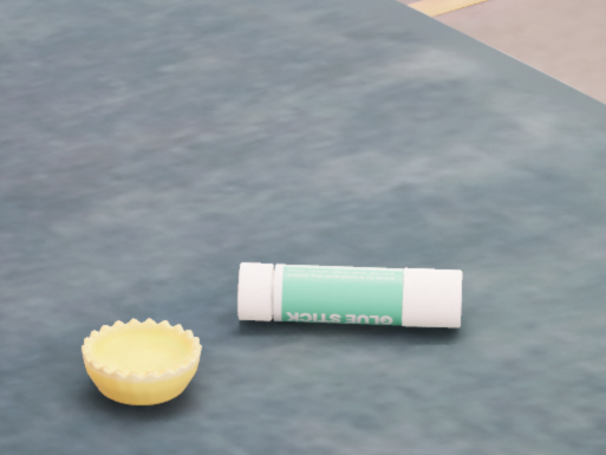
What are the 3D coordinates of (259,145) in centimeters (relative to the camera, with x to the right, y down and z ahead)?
(-2.1, -3.8, 139.3)

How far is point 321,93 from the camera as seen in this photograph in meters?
1.451

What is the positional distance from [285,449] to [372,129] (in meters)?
0.309

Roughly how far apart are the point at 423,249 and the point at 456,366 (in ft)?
0.354

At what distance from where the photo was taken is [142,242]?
129.8 cm

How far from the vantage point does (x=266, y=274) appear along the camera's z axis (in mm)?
1220

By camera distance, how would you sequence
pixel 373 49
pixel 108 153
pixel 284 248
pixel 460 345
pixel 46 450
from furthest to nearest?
pixel 373 49 > pixel 108 153 > pixel 284 248 > pixel 460 345 > pixel 46 450

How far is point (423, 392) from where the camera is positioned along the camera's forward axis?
3.868 ft

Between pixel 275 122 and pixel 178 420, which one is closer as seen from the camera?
pixel 178 420

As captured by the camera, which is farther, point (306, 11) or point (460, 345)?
point (306, 11)

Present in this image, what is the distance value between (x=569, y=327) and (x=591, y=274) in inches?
2.03

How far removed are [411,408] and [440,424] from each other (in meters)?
0.017

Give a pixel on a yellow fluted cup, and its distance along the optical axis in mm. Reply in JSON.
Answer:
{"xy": [132, 352], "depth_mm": 1181}

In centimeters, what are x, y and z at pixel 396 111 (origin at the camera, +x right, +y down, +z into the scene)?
(4.5, -5.6, 143.3)

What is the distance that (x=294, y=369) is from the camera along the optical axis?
3.921 feet

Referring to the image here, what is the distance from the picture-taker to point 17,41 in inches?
59.26

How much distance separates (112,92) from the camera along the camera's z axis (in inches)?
57.01

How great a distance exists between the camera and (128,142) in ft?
4.576
